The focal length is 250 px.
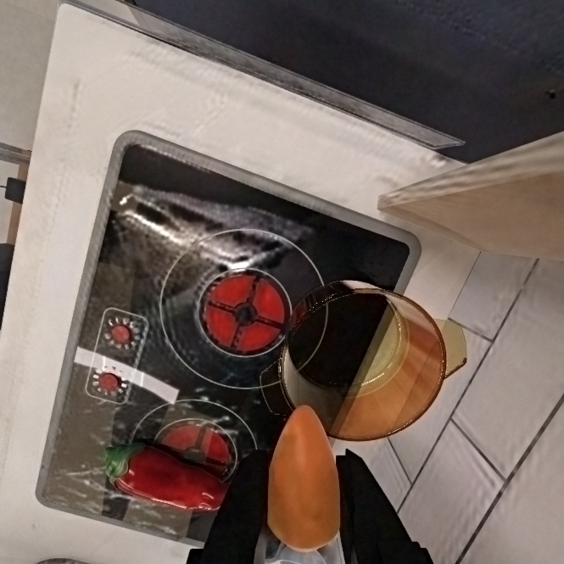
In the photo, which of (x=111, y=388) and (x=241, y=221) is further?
(x=111, y=388)

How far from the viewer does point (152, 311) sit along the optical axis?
0.164 meters

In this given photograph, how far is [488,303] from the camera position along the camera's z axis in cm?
14.5

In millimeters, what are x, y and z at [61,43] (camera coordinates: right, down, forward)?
(-121, -131, 135)

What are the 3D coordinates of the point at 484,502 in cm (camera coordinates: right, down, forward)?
(9.0, 9.7, 11.6)

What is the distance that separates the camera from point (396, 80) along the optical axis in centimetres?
29.9

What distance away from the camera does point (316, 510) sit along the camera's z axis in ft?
0.310

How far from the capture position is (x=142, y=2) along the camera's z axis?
1.047 feet

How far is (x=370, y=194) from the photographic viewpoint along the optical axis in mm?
153

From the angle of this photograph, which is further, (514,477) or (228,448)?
(228,448)

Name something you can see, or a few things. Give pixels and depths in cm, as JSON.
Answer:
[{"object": "brown orange pot", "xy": [325, 365], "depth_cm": 17.1}, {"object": "orange toy vegetable", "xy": [293, 501], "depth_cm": 9.5}, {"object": "red chili", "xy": [187, 488], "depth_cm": 17.0}]

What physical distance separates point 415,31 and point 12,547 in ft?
1.862

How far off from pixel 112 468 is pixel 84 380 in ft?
0.192

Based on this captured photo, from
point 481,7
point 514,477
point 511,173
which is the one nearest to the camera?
point 511,173

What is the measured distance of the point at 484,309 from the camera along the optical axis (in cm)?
14.6

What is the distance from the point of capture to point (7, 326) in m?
0.170

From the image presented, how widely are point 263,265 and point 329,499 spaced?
0.114 meters

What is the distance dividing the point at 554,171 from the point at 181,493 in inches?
9.15
